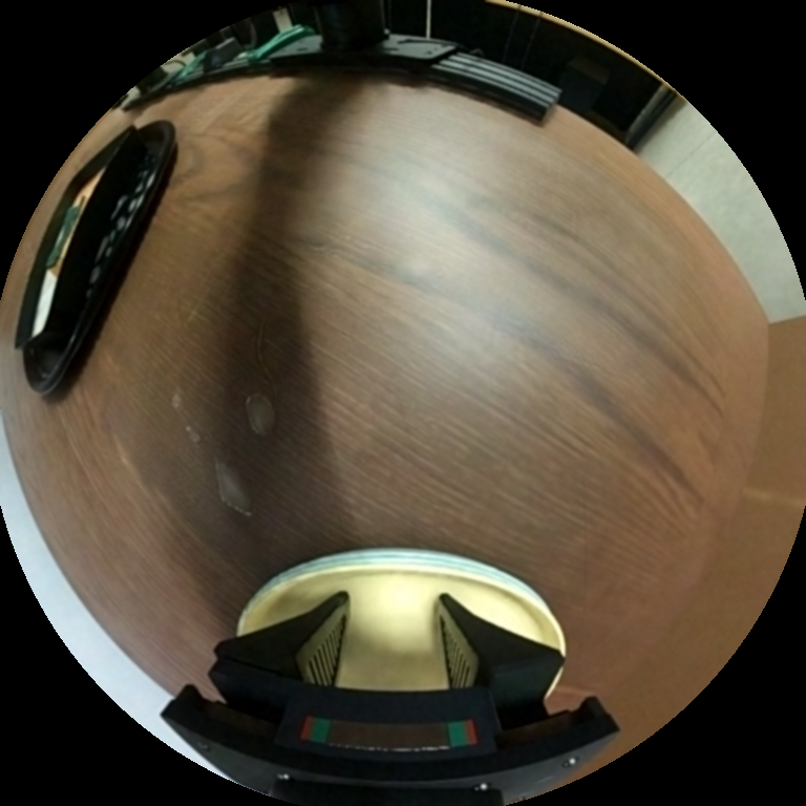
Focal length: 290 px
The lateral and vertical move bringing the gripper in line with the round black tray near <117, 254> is 22 centimetres to the left and 21 centimetres up.
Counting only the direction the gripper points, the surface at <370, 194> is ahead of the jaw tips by 2 centimetres.
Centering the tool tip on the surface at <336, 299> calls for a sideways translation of 3 centimetres to the left.
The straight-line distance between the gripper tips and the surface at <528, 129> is 33 centimetres.
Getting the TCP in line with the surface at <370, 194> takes 1 centimetre to the left and 22 centimetres up.
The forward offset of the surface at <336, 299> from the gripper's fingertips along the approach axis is 2 centimetres.
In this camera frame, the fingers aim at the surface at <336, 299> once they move up.
